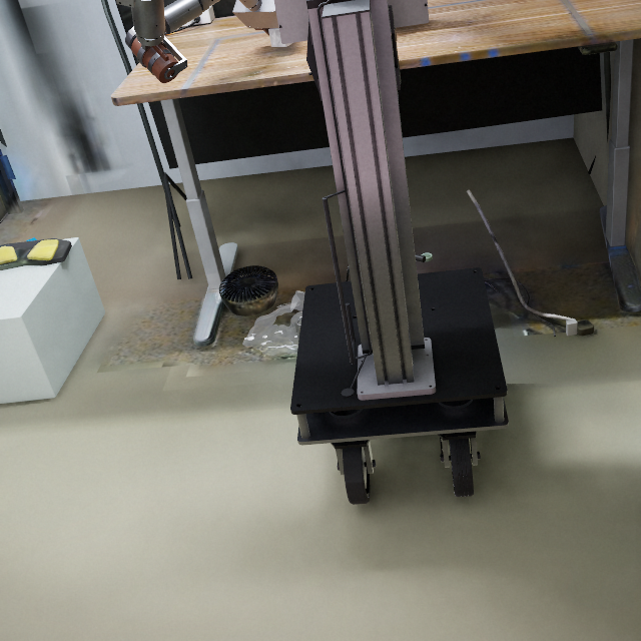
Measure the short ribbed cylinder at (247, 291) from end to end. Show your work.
True span: about 20.6 cm
Endpoints: (221, 300), (278, 281)
Span in pixels = sqrt((278 - 221)^2 + (300 - 281)^2) = 60 px
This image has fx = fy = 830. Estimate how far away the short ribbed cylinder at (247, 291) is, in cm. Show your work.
Distance from the camera = focal length * true span / span in pixels = 830 * 20.6 / 60 = 285.0 cm
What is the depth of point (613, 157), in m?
2.629
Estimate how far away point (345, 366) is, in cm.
191.5
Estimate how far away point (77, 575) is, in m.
2.012
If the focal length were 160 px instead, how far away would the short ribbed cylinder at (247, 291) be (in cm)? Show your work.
Distance from the camera = focal length * true span / span in pixels = 160 * 20.6 / 60 = 54.9 cm
